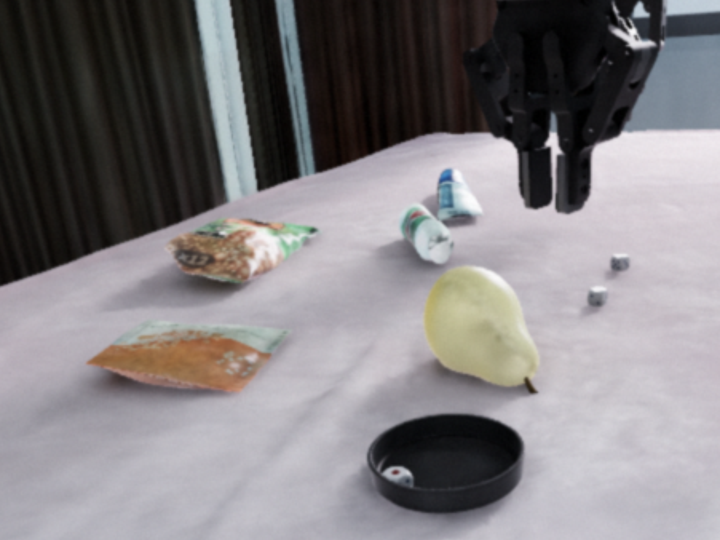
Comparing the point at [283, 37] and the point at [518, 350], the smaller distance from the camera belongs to the point at [518, 350].
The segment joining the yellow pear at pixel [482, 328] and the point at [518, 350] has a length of 3 centimetres.
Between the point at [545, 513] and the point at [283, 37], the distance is 131 centimetres.
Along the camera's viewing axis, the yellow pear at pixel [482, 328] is 52 centimetres out.
